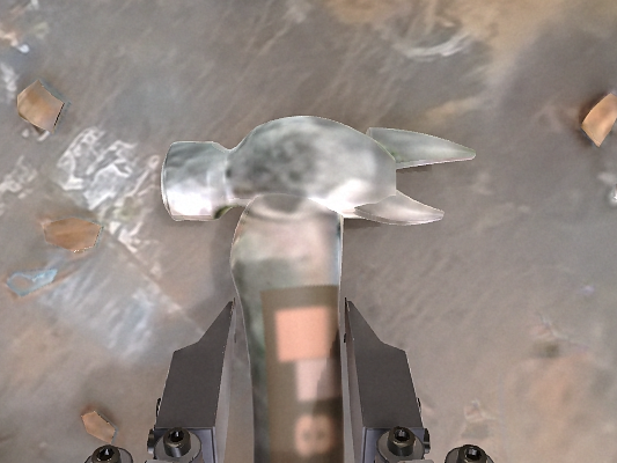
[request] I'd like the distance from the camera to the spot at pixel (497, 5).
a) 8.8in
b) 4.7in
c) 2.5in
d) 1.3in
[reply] a) 8.8in
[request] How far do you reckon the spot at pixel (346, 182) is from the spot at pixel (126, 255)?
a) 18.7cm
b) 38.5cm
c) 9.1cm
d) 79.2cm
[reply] c) 9.1cm
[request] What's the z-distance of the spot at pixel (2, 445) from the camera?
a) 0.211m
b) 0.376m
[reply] a) 0.211m
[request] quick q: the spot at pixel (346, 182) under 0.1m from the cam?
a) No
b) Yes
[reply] a) No
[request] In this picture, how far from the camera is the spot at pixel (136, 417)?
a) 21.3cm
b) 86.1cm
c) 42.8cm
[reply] a) 21.3cm
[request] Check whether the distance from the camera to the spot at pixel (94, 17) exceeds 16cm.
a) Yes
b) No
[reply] a) Yes
